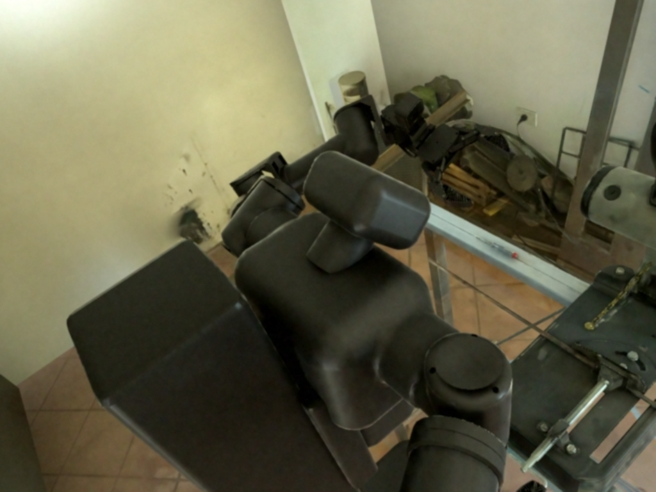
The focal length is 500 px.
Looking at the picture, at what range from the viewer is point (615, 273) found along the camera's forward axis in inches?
39.61

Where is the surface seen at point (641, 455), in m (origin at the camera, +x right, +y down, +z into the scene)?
(1.052, 0.704, 1.690)

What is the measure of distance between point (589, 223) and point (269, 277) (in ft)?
7.39

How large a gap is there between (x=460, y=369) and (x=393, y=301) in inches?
4.55

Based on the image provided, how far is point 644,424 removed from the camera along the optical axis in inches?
32.68

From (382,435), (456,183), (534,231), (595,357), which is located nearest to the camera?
(382,435)

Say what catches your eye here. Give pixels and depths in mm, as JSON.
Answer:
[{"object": "long metal rod", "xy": [463, 281], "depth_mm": 1124}]

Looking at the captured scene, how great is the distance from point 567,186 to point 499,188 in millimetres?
329

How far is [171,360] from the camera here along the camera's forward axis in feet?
1.55

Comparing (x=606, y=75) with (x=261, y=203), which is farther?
(x=606, y=75)

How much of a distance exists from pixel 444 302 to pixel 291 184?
788 mm

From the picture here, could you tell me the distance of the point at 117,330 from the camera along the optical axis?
506mm

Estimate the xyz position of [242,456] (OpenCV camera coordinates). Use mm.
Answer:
(-103, 253, 604)

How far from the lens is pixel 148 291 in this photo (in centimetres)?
53.6

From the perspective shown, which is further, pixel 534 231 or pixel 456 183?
pixel 456 183

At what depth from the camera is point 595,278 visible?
101.9 centimetres

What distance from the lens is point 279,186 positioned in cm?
80.6

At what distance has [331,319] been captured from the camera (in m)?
0.56
